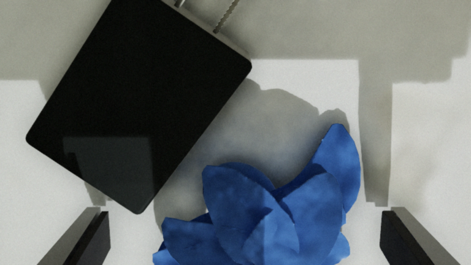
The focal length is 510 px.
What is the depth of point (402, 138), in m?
0.163
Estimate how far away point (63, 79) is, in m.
0.132
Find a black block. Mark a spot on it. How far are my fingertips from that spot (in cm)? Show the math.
Where the fingertips would meet: pixel (245, 228), depth: about 15.6 cm
Black block: pixel (116, 128), depth: about 13.5 cm
Forward = object depth - fingertip depth = 13.5 - 15.6 = -2.1 cm
Right of the fingertips: about -3.4 cm
Down from the fingertips: about -3.0 cm
Straight-line distance = sqrt(forward^2 + right^2 + down^2) = sqrt((-2.1)^2 + (-3.4)^2 + (-3.0)^2) = 5.0 cm
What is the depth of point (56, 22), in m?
0.154
